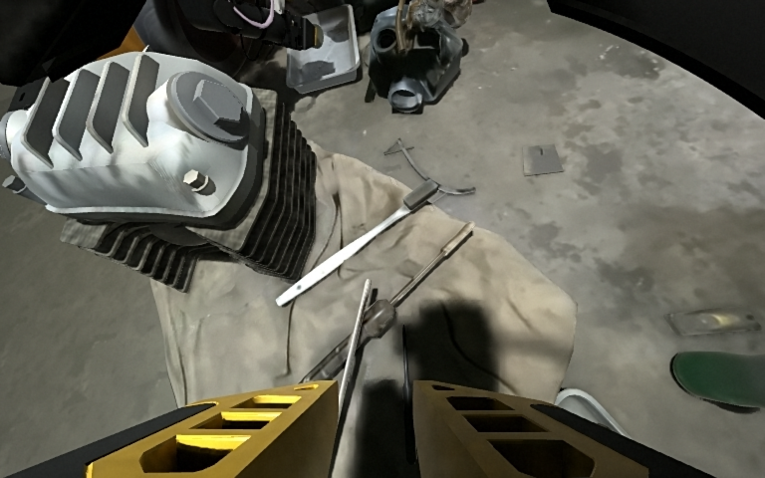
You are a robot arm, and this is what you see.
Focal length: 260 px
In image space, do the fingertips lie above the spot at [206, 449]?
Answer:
yes
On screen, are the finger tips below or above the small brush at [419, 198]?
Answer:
below
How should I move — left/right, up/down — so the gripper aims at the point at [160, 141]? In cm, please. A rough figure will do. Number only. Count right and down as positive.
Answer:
-11, -9
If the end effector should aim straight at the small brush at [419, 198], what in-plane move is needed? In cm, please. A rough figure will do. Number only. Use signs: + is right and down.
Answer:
+3, -7
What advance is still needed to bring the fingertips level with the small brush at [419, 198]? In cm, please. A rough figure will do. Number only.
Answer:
14
